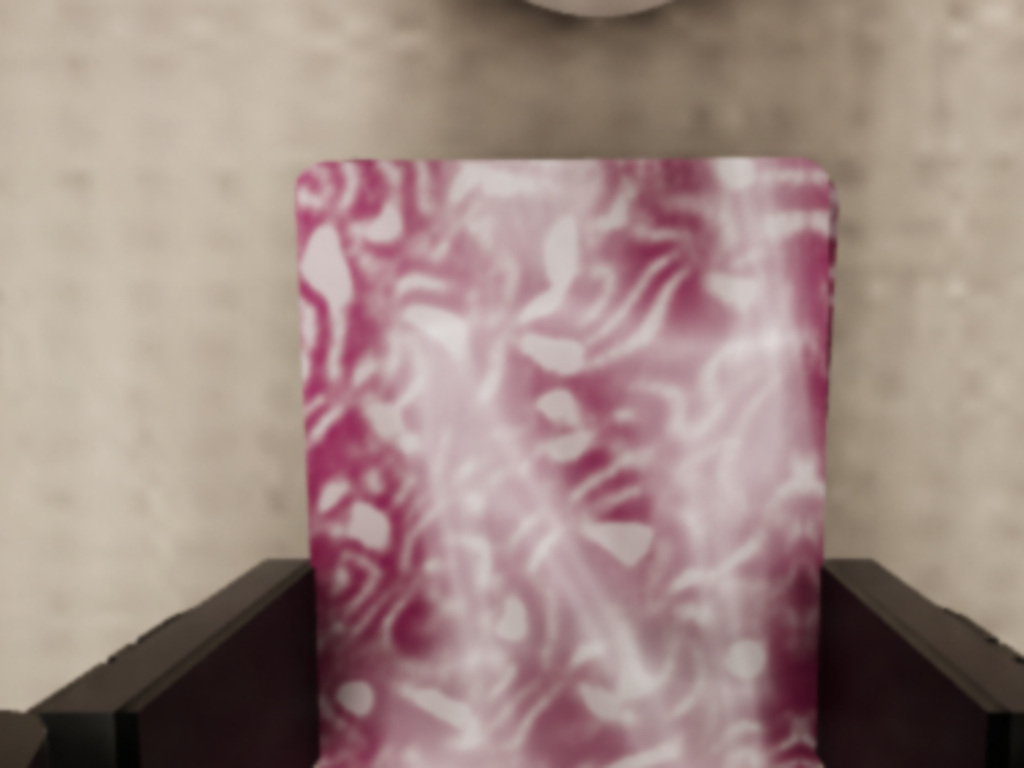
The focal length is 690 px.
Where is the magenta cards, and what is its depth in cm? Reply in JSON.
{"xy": [667, 540], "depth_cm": 7.6}
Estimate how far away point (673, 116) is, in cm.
10.0
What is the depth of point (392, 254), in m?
0.074
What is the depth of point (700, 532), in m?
0.076
